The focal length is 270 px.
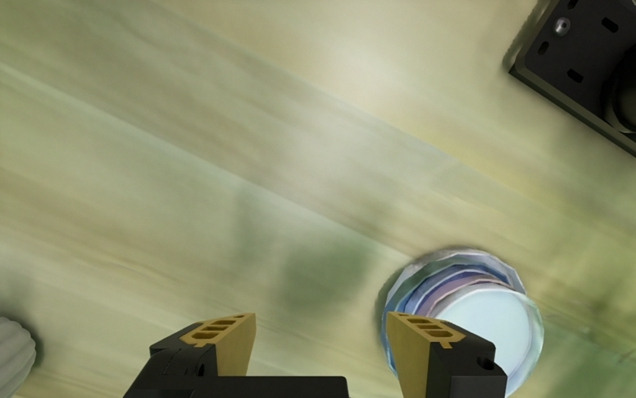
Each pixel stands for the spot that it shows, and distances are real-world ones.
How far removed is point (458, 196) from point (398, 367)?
17.1cm

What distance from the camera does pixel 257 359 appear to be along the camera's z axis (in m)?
0.295

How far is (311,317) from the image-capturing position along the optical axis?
0.285m

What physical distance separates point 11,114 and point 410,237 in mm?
362

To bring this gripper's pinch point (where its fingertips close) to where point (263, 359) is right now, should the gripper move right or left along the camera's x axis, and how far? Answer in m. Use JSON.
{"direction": "left", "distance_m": 0.061}

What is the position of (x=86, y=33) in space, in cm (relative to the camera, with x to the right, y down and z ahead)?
(-18.2, -12.9, 21.5)

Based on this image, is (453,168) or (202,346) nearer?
(202,346)

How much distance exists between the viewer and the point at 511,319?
25.0 centimetres

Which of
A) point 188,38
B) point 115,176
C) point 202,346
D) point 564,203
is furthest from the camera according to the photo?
point 564,203

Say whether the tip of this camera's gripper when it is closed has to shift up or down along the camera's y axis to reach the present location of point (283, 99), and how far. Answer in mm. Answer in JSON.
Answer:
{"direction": "up", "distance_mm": 162}

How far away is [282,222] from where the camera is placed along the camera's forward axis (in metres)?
0.259

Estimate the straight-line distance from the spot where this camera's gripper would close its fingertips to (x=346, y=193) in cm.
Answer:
12.0

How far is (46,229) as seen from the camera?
0.251 meters

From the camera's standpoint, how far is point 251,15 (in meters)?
0.217

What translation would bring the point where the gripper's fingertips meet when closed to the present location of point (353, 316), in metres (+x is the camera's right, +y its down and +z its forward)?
(0.034, 0.046, 0.115)

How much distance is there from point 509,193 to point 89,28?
0.386 metres

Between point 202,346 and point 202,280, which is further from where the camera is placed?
point 202,280

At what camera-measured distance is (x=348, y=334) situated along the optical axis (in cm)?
29.3

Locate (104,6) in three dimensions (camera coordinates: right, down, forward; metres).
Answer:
(-0.164, -0.148, 0.211)

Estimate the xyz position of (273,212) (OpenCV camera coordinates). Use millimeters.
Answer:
(-41, 12, 257)

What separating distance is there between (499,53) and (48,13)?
1.185 feet

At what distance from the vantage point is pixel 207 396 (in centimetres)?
8.2

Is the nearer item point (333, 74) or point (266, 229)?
point (333, 74)

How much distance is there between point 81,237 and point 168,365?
233 mm

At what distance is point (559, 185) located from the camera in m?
0.263

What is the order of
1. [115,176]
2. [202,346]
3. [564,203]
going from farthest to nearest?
[564,203] → [115,176] → [202,346]

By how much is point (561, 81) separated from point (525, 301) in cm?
18.8
